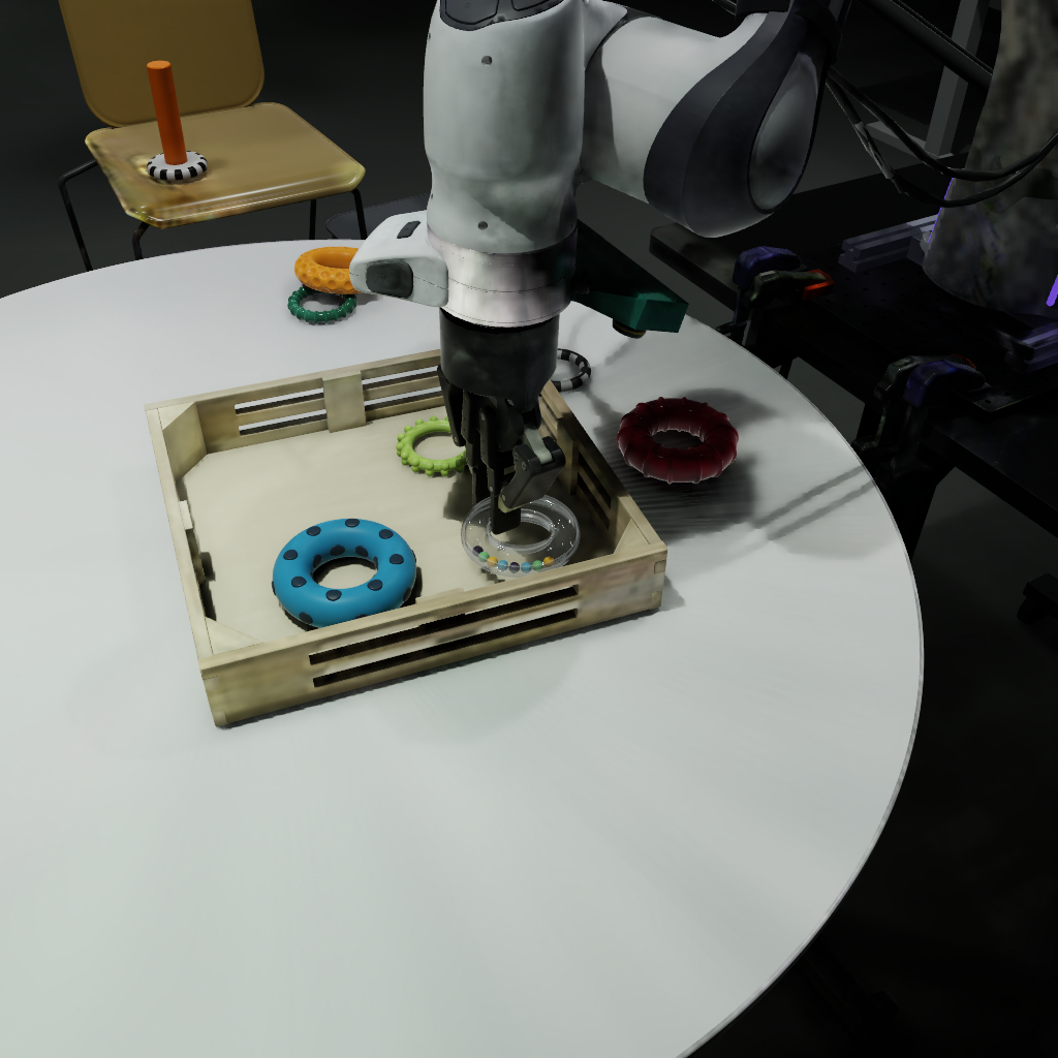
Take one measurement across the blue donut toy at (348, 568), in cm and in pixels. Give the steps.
Actual size ≈ 9.7 cm
Edges: (271, 587), (414, 552)
Apparent size = sqrt((414 - 271)^2 + (587 - 552)^2) = 147 px
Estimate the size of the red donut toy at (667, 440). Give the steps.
Actual size ≈ 9.6 cm
Edges: (615, 440), (738, 440)
Apparent size = 738 - 615 = 123 px
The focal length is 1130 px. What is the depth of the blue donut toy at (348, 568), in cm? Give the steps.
Depth = focal length * actual size / apparent size = 1130 * 9.7 / 147 = 74.6 cm
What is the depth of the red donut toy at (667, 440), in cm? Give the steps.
Depth = focal length * actual size / apparent size = 1130 * 9.6 / 123 = 88.2 cm
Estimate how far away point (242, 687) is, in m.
0.673
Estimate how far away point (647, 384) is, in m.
0.974
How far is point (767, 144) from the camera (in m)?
0.589
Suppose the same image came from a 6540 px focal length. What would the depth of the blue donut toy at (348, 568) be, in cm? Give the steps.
Depth = focal length * actual size / apparent size = 6540 * 9.7 / 147 = 431.6 cm
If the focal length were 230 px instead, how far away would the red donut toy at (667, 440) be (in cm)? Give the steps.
Depth = focal length * actual size / apparent size = 230 * 9.6 / 123 = 18.0 cm
